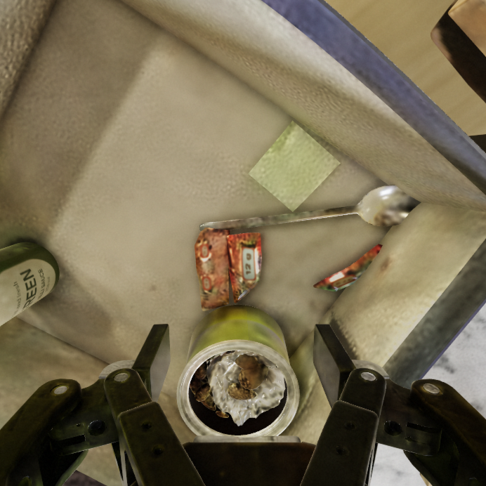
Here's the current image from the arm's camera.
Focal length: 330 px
The lateral offset of the red snack packet at pixel (211, 291) from the gripper fingertips is 2.1cm to the left.
Measured against the claw, the sticky note lies right.
The remaining forward travel before the fingers are even with the open container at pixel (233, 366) is 7.4cm.
The lateral move that lines the hand up with the sweet at pixel (334, 279) is 8.0cm to the right.
The range from the camera to the sticky note is 25.0cm.
